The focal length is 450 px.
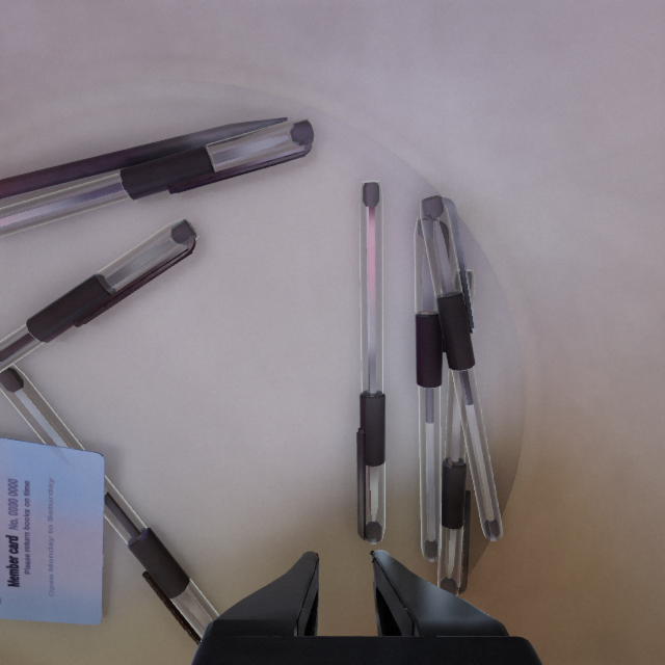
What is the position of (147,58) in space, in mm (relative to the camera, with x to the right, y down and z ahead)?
(-58, -86, 142)

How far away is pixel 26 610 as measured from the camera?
18.9 cm

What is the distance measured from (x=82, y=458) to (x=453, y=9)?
0.603ft

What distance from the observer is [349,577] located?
8.25 inches

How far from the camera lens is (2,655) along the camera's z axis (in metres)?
0.19

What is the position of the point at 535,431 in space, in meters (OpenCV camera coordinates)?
(0.087, 0.043, 0.194)

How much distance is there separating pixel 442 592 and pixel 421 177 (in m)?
0.14

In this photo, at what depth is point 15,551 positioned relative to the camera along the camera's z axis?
0.18 m

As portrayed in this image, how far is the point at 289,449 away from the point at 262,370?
0.04m

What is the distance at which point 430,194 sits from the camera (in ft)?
0.56

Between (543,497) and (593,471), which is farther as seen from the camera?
(543,497)

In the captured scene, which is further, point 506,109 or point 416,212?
point 416,212

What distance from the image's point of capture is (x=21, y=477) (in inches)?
6.80

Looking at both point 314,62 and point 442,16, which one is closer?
point 442,16

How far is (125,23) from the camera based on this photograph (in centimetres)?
12.5

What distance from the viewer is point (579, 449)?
0.572 feet

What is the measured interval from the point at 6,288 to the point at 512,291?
0.623 feet
